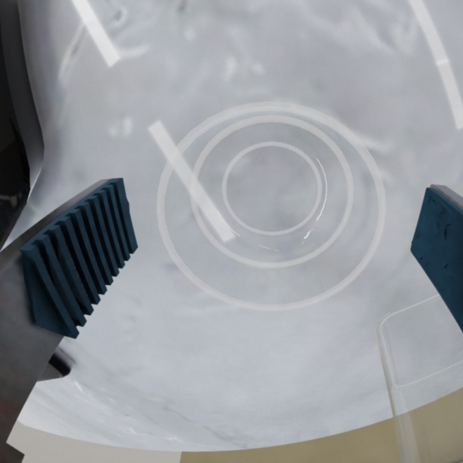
required lateral move for the small clear glass at pixel (x=242, y=177):
Left.
approach-axis distance from the gripper tips to pixel (x=13, y=82):
0.029 meters.
TCP aim correction toward pixel (x=6, y=135):
0.126 meters left, 0.034 meters up.
Wrist image vertical direction from the gripper's centerline for pixel (x=13, y=82):
Up.
remaining stroke from fingertips to the small clear glass at pixel (x=242, y=177):
0.049 meters.
pixel (x=13, y=82) left/right from fingers:
0.124 meters left.
